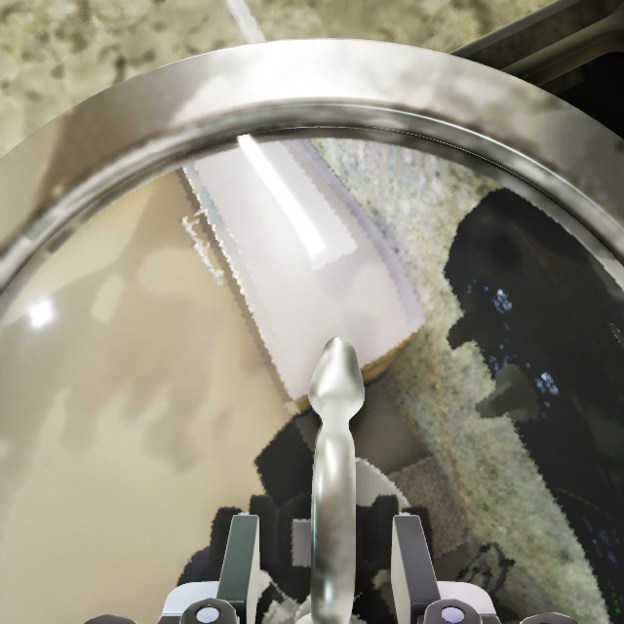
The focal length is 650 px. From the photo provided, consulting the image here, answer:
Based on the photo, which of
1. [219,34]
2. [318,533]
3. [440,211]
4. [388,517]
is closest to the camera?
[318,533]

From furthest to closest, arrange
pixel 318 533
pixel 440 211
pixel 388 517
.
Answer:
pixel 440 211 → pixel 388 517 → pixel 318 533

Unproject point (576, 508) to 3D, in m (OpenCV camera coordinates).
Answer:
(0.083, 0.061, 0.202)

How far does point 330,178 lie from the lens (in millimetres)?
218

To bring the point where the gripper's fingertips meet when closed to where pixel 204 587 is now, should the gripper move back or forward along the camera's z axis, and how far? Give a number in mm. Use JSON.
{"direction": "back", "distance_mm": 31}

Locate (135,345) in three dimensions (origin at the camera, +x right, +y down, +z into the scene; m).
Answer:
(-0.057, 0.011, 0.207)

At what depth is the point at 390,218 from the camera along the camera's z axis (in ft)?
0.70

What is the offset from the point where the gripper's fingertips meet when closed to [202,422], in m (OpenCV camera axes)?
(-0.038, -0.032, 0.017)

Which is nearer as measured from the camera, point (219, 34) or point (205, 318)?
point (205, 318)

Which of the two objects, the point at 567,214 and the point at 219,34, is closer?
the point at 567,214

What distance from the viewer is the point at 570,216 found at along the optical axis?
221 mm

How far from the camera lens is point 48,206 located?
0.697 ft

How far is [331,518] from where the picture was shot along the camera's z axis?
161 mm

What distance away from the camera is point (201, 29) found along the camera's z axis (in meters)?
0.30

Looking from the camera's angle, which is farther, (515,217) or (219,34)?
(219,34)

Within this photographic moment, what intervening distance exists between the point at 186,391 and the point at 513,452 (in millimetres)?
104

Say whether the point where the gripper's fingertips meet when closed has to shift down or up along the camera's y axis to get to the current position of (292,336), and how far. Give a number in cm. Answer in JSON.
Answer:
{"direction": "up", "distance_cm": 5.8}

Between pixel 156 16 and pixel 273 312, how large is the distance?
18.0cm

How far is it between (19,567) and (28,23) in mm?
241

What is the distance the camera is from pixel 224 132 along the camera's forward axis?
0.730 ft

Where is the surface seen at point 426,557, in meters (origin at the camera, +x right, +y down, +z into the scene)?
(0.028, 0.060, 0.159)

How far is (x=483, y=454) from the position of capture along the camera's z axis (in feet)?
0.66

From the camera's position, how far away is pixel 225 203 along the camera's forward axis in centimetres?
21.7

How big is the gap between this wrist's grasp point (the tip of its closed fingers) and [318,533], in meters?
0.02

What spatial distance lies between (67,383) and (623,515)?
182mm

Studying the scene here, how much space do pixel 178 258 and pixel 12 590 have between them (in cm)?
11.7

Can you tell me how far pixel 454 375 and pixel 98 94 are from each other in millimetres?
149
